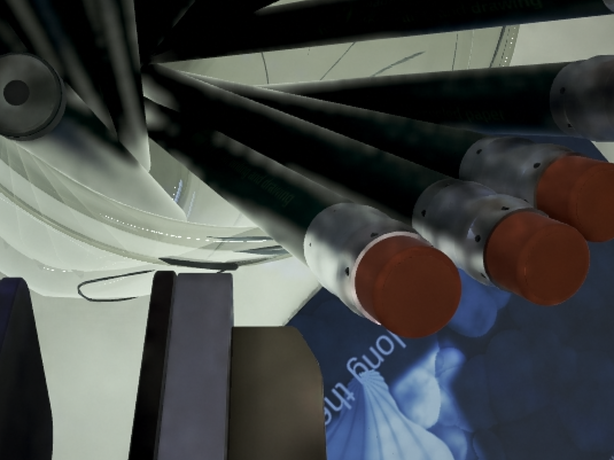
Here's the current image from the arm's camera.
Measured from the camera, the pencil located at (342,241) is 8 cm away.
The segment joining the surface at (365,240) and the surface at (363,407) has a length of 19 cm.
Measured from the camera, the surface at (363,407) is 27 cm away.
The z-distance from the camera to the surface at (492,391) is 28 cm.
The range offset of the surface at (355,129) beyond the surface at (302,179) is 2 cm.
